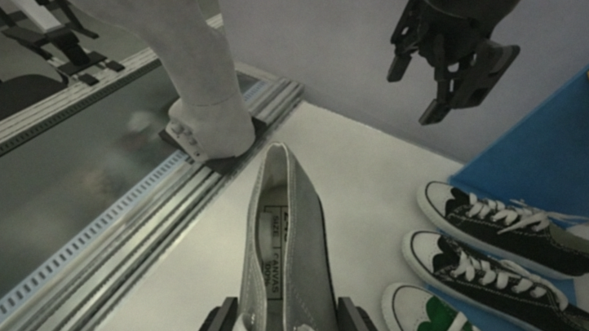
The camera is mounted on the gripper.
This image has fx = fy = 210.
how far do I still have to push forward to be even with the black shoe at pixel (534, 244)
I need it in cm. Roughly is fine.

20

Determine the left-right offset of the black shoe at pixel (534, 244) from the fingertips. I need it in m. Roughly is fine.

0.39 right

